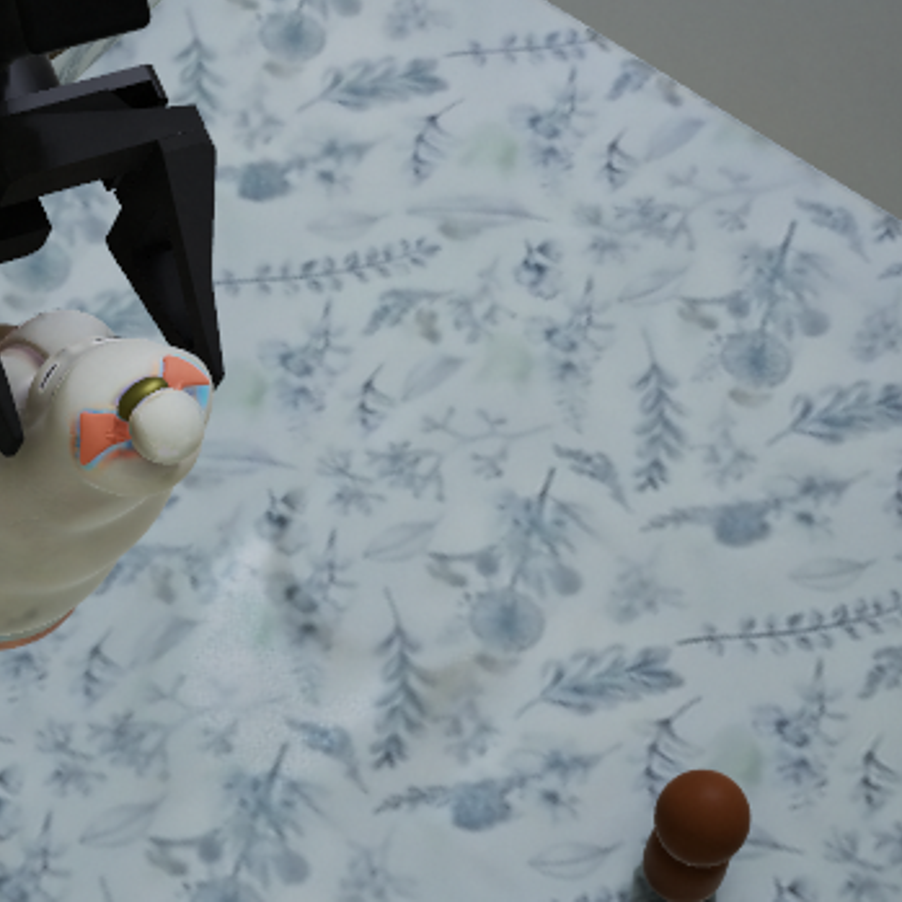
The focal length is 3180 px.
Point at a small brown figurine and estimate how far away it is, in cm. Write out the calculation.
Position in the image: (688, 854)
Edges: (654, 816), (731, 855)
Size in the image = sqrt((731 - 654)^2 + (855 - 816)^2) = 86 px
Physical size ≈ 3.1 cm
Depth = focal length * physical size / size in the image = 3180 * 3.1 / 86 = 114.6 cm
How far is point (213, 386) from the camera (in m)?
1.021
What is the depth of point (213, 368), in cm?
101.6
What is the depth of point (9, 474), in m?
1.003
